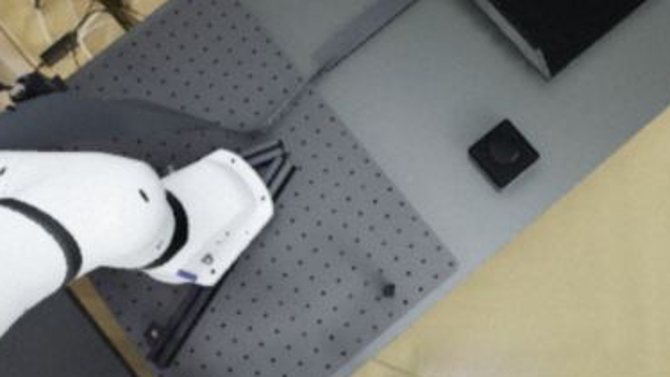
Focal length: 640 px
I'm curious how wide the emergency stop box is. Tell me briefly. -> 3.4 inches or so.
